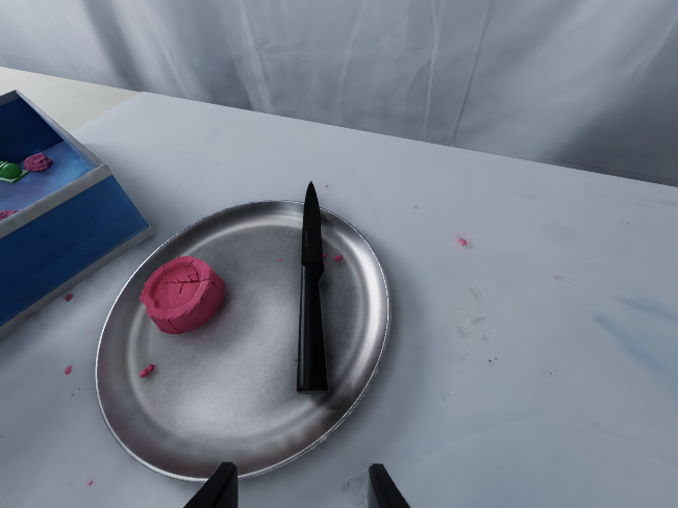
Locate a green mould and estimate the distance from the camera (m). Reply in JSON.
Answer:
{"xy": [4, 171], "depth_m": 0.410}

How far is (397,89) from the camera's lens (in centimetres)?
44.2

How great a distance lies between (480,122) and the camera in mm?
425

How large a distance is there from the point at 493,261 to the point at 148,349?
0.328m

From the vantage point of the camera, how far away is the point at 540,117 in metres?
0.383

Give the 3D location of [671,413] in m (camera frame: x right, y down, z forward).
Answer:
(0.212, 0.103, 0.198)

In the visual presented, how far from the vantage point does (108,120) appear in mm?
538

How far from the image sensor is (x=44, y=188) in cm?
40.4

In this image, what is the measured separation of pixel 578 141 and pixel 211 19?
0.615 m

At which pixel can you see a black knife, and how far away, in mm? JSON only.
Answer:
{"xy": [315, 380], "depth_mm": 197}

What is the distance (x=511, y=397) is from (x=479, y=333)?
4.7cm

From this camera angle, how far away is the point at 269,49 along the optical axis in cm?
49.0

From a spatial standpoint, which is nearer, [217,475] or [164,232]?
[217,475]

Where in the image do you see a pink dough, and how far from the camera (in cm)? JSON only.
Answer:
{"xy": [155, 286], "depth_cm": 24.9}

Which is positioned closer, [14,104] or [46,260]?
[46,260]

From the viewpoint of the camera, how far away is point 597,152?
0.381 meters

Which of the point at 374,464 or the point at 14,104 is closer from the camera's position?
the point at 374,464

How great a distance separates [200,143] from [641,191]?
0.573 meters

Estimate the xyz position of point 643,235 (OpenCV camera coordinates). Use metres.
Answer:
(0.279, -0.017, 0.285)

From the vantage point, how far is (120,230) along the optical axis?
29.9cm
